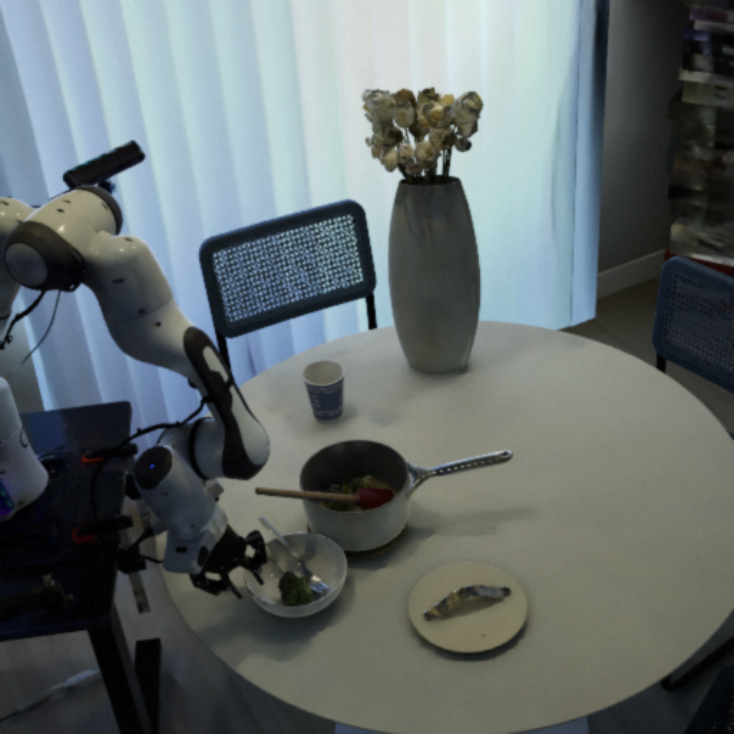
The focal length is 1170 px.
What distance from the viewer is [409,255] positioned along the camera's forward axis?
2362 millimetres

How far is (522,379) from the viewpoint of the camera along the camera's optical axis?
8.207 ft

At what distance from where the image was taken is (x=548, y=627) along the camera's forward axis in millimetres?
1952

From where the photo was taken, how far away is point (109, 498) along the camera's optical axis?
2.17m

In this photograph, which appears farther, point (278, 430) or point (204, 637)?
point (278, 430)

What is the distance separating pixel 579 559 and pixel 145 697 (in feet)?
3.86

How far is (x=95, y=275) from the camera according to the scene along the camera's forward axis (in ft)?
5.59

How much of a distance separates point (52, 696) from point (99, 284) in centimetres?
150.4

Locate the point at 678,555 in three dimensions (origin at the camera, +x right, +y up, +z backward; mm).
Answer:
(550, -333, -2060)

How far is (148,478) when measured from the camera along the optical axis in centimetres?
176.2

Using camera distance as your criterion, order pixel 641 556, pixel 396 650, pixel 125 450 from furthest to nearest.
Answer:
1. pixel 125 450
2. pixel 641 556
3. pixel 396 650

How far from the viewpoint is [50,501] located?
2157mm

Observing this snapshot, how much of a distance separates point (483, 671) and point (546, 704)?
11.6cm

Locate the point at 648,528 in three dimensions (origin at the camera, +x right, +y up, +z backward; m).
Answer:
(0.511, -0.293, -2.118)

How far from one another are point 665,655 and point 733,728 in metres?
0.36

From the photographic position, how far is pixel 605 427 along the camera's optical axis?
7.718ft

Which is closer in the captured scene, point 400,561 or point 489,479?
point 400,561

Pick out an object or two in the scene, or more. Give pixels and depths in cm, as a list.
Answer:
- wooden spatula [380, 498]: 216.9 cm
- fork [313, 579]: 205.0 cm
- flowers [415, 111]: 227.4 cm
- vase [429, 227]: 231.6 cm
- chair [369, 275]: 310.4 cm
- saucepan [344, 462]: 221.6 cm
